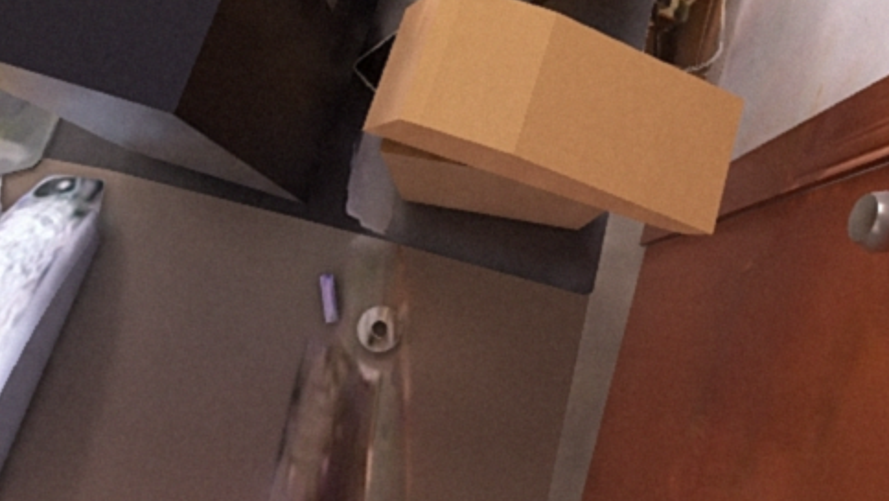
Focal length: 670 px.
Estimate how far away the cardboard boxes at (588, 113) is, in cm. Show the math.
Physical size: about 27.2 cm
Edges: (392, 49), (730, 160)
Size in the image = sqrt((730 - 392)^2 + (160 - 49)^2) = 356 px
Depth = focal length * physical size / size in the image = 670 * 27.2 / 356 = 51.2 cm
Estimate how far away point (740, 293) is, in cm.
87.4
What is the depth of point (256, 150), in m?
0.572
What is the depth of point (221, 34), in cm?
44.9
